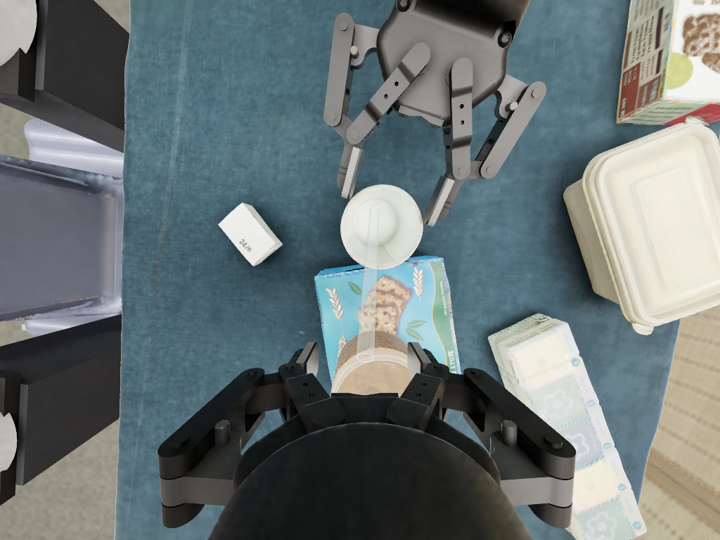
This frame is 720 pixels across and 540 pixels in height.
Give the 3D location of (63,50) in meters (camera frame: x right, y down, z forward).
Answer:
(-0.358, -0.265, 0.300)

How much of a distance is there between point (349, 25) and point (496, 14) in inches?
3.21

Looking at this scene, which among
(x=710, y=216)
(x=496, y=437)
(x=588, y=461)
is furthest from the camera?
(x=588, y=461)

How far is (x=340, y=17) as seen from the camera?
14.9cm

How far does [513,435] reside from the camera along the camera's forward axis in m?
0.09

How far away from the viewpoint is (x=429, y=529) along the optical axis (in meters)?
0.04

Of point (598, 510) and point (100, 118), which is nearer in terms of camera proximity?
point (598, 510)

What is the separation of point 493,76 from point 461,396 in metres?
0.19

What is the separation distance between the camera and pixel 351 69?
17.2cm

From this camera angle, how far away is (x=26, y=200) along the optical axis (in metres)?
0.33

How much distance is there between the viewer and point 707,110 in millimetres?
257

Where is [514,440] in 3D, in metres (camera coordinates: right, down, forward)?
(0.056, 0.062, 0.090)

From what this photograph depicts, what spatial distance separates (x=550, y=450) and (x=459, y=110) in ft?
0.58

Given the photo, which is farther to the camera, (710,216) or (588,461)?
(588,461)

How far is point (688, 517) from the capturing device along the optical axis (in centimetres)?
54.0

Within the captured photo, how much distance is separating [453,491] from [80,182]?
2.035 feet

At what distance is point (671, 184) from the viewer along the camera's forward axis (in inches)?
9.16
